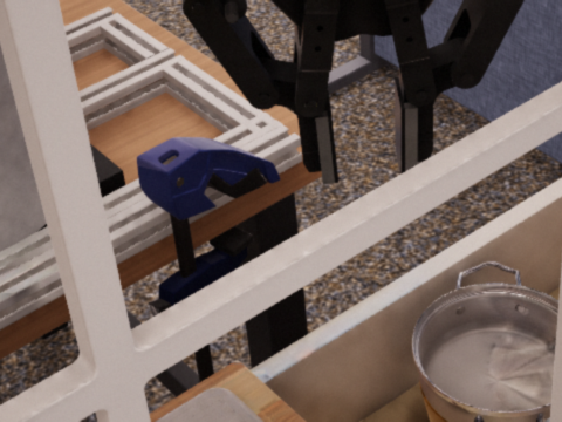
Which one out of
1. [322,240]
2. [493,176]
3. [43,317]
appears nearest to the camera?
[322,240]

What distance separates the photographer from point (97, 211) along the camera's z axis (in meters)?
0.204

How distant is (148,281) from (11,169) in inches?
31.73

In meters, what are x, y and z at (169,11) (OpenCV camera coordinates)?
(-0.176, -0.315, 2.041)

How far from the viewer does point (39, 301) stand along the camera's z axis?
0.751 m

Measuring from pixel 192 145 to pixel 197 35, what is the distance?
1238mm

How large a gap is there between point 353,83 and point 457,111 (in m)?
0.163

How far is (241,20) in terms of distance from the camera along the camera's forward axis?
19.65 inches

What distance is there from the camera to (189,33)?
1985 millimetres

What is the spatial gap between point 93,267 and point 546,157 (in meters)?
1.517

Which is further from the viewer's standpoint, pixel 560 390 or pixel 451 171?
pixel 560 390

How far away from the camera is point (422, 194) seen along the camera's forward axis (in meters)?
0.256

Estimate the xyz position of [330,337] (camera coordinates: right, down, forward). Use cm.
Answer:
(2.8, 7.1, 73.2)

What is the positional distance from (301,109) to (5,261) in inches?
12.42

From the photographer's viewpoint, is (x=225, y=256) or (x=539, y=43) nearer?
(x=225, y=256)

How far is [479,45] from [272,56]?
8.3 centimetres

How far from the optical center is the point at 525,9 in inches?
60.50

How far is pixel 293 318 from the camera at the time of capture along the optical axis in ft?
3.189

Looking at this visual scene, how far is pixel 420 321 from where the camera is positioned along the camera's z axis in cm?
74.4

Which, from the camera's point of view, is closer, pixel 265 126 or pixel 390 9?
pixel 390 9

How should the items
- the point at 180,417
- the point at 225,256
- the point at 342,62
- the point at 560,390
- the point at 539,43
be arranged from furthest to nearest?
the point at 342,62, the point at 539,43, the point at 225,256, the point at 180,417, the point at 560,390

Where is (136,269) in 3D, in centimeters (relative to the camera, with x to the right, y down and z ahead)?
(-8.9, 3.6, 79.6)

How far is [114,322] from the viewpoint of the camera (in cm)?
21.9
